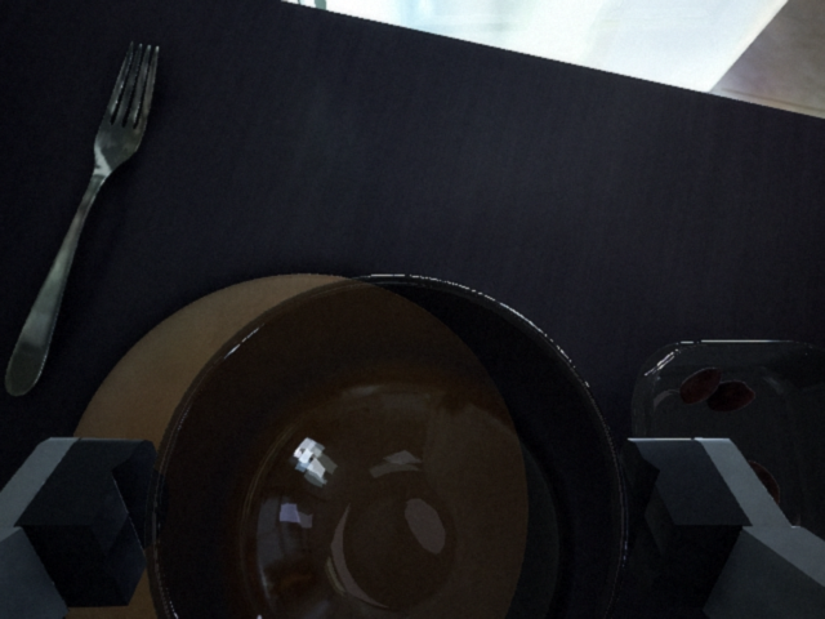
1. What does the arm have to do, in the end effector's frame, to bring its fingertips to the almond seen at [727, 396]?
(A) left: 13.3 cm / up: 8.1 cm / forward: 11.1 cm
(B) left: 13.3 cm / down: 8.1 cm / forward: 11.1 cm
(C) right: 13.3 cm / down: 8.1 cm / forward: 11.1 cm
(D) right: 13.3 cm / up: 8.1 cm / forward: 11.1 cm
C
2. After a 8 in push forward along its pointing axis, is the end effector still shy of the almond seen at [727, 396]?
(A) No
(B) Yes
A
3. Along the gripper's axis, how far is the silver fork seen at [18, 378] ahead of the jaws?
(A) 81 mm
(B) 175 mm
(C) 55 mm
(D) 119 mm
D
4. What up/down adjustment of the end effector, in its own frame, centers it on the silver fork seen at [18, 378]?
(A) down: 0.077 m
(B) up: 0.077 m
A
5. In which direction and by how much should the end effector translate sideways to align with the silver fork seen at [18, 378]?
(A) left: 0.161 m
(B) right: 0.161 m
A
